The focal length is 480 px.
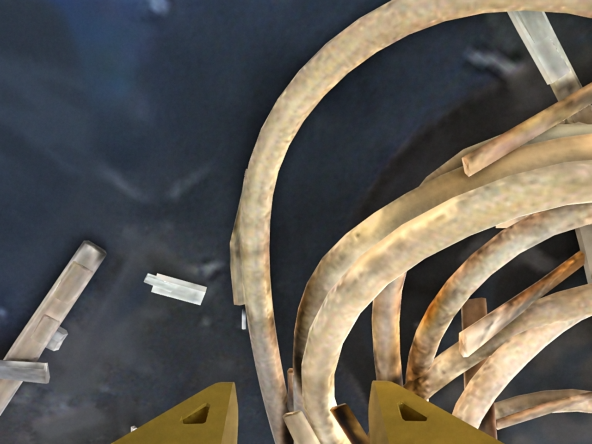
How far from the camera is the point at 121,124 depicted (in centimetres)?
14.2

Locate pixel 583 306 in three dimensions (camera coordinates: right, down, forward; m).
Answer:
(0.078, 0.023, 0.132)

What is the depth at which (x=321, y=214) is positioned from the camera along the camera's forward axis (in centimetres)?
15.3

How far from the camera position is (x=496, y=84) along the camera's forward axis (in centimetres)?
13.3

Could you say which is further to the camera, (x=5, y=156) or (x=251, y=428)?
(x=251, y=428)

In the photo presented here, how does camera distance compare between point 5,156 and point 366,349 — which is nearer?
point 5,156

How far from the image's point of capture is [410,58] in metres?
0.131

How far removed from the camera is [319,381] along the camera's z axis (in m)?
0.113

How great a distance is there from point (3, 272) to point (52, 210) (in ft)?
0.109

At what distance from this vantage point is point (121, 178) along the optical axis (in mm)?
150

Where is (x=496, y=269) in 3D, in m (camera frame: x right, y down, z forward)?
(0.051, 0.012, 0.124)

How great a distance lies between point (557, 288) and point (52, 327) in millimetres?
174

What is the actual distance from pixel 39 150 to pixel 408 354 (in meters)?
0.142

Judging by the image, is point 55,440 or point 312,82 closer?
point 312,82

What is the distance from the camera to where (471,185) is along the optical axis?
10.7 cm

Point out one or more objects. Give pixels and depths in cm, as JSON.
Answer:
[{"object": "offcut strip", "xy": [34, 338], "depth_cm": 17.2}, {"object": "curved rattan strip", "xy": [569, 178], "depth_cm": 9.0}]

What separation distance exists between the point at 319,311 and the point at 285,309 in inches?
2.53

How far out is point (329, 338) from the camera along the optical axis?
0.107 m
